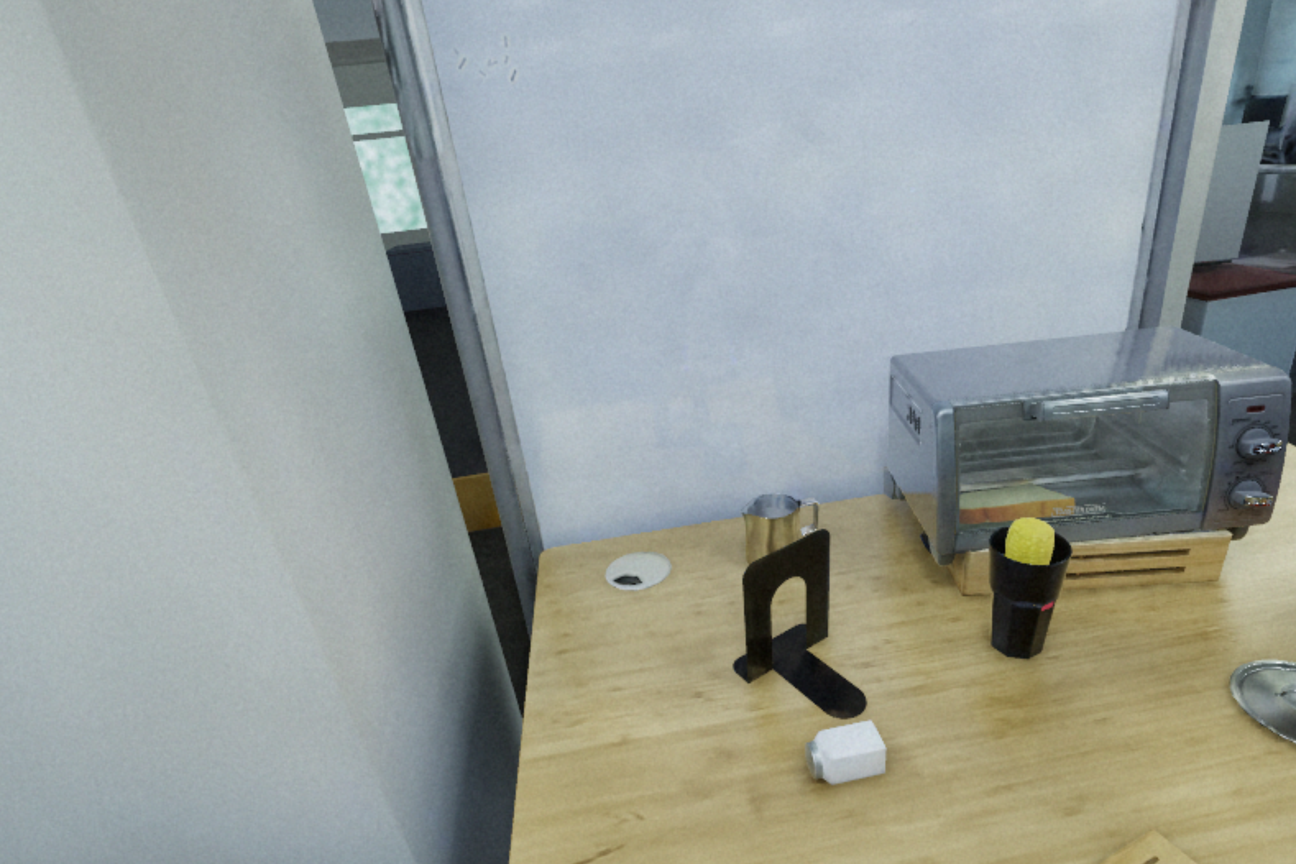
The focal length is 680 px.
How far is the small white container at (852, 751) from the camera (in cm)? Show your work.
Physical size ≈ 7.2 cm
Edge pixels: (806, 762), (885, 745)
Size in pixels = √((885 - 806)² + (762 - 745)²) = 81 px
Distance = focal length × physical size / size in pixels = 680 × 7.2 / 81 = 60.4 cm
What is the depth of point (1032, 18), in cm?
88.7
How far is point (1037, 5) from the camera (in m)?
0.88
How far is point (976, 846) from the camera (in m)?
0.55
